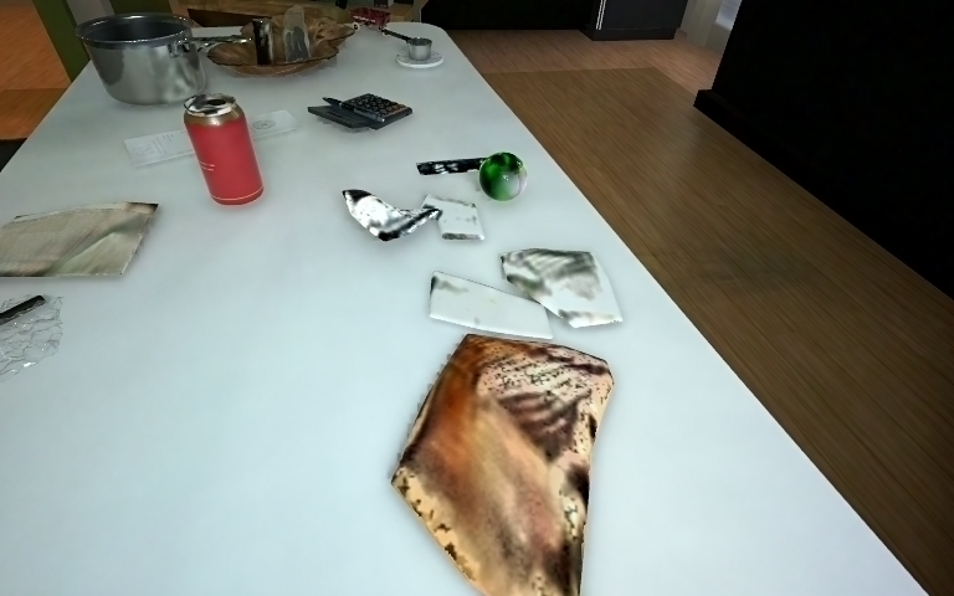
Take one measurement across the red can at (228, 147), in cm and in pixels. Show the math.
True size: about 6.7 cm
Endpoints: (196, 158), (252, 139)
Size in pixels = sqrt((252 - 196)^2 + (158 - 139)^2) = 59 px
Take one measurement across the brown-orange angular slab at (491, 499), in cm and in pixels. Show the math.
True size: about 20.8 cm
Endpoints: (477, 589), (517, 340)
Size in pixels = sqrt((517 - 477)^2 + (589 - 340)^2) = 252 px
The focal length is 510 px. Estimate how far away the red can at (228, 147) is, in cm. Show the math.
Distance from the camera = focal length * true size / size in pixels = 510 * 6.7 / 59 = 57.9 cm
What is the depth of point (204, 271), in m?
0.551
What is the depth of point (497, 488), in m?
0.365
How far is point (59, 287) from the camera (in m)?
0.522
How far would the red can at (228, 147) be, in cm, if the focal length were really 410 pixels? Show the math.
Distance from the camera = focal length * true size / size in pixels = 410 * 6.7 / 59 = 46.6 cm
